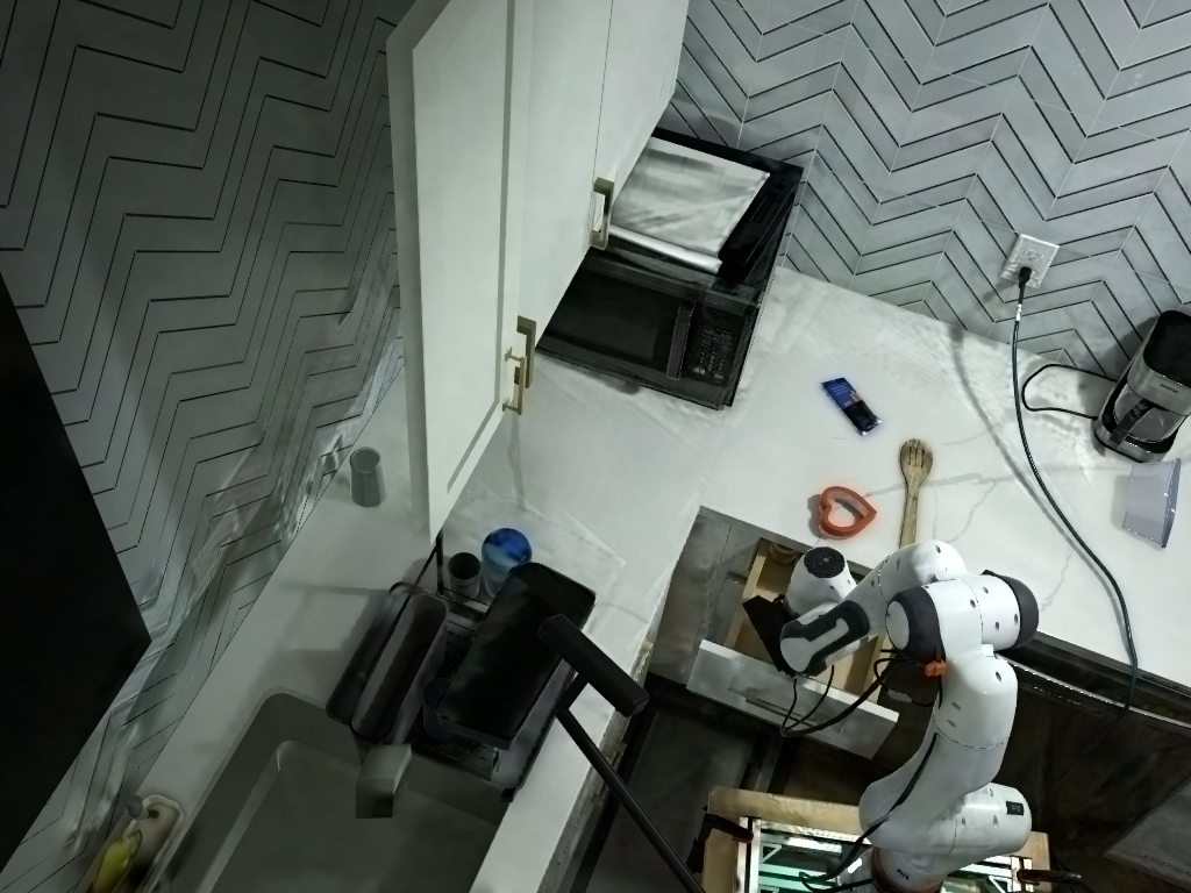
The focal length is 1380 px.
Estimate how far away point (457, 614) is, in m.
2.35
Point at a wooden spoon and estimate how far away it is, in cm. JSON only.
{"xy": [907, 538], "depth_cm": 255.0}
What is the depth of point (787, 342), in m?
2.81
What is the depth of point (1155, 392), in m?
2.55
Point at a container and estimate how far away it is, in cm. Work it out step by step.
Pixel: (1138, 515)
Edges: (1143, 537), (1154, 463)
Apparent size = sqrt((1154 - 1143)^2 + (537 - 463)^2) = 75 px
Real size ≈ 14.0 cm
Distance = focal length * real size / apparent size = 1380 * 14.0 / 75 = 257.6 cm
